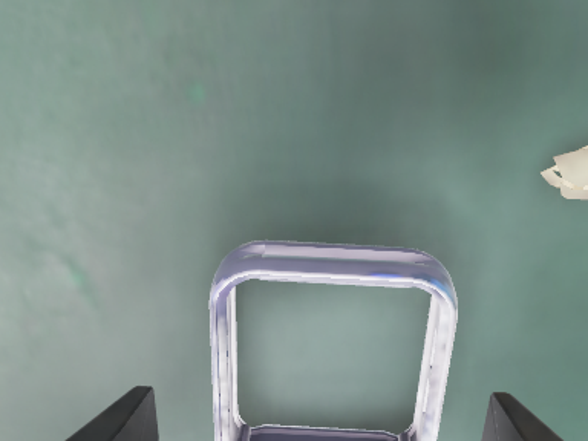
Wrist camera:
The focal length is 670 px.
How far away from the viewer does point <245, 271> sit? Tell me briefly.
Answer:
Looks like 10.8 cm.
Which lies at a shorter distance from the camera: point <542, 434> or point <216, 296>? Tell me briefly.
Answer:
Point <542, 434>.
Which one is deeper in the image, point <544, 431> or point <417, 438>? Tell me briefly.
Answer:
It would be point <417, 438>.
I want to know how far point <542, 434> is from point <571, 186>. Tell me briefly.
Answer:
Looks like 4.1 cm.
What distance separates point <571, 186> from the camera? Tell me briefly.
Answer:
10.8 cm or so.
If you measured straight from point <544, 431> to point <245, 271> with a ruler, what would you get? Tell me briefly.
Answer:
My estimate is 5.0 cm.
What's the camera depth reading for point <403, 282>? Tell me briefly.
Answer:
Depth: 10.9 cm.
